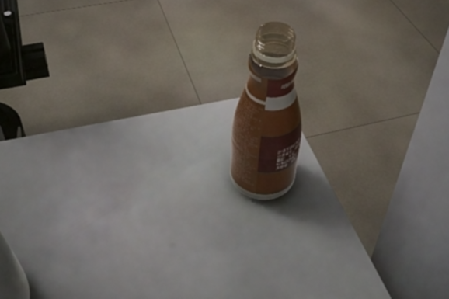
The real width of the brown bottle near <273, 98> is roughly 5.2 centimeters.
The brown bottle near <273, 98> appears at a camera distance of 45.4 centimeters.
